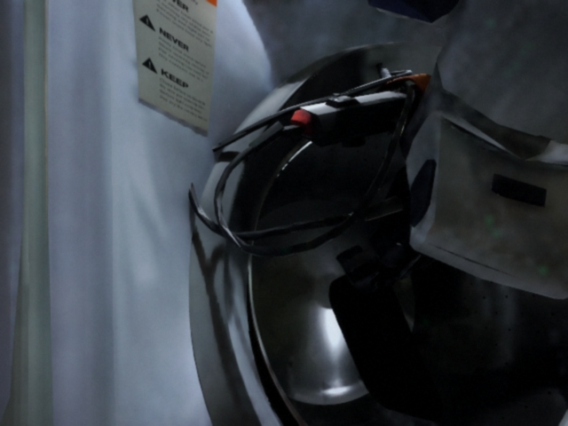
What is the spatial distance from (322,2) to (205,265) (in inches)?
10.38

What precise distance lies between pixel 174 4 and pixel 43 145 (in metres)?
0.13

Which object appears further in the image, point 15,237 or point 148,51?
point 148,51

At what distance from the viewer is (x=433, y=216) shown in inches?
4.54

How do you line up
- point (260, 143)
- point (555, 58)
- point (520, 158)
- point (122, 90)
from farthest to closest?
point (260, 143) → point (122, 90) → point (520, 158) → point (555, 58)

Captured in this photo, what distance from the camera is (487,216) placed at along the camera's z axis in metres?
0.11

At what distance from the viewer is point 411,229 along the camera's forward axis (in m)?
0.13

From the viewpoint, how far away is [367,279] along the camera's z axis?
224 mm

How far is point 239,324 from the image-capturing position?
0.738 feet

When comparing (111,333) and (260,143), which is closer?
(111,333)

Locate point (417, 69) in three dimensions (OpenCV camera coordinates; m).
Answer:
(0.153, -0.164, 0.327)

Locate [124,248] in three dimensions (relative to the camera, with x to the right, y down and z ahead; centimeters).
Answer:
(-7.6, 1.7, 13.7)

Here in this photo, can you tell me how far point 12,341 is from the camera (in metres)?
0.10

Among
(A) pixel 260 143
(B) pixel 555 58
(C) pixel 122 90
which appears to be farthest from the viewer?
(A) pixel 260 143

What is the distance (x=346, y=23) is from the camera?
285mm

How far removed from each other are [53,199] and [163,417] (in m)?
0.12

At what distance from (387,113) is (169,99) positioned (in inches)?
5.72

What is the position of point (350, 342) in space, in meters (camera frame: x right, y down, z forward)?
(0.091, 0.178, 0.394)

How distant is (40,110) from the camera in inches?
4.62

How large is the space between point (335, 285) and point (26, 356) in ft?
1.12

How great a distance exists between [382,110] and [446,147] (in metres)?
0.09

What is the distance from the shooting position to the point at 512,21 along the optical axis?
0.344 ft

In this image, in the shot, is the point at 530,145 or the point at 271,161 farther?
the point at 271,161
